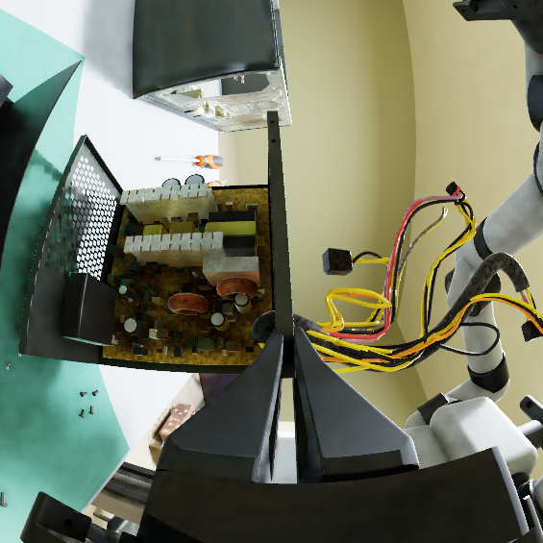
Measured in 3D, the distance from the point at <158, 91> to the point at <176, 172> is 150 millimetres.
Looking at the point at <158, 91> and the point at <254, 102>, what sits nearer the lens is the point at <158, 91>.
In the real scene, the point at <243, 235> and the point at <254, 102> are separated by 304 millimetres, point to point.
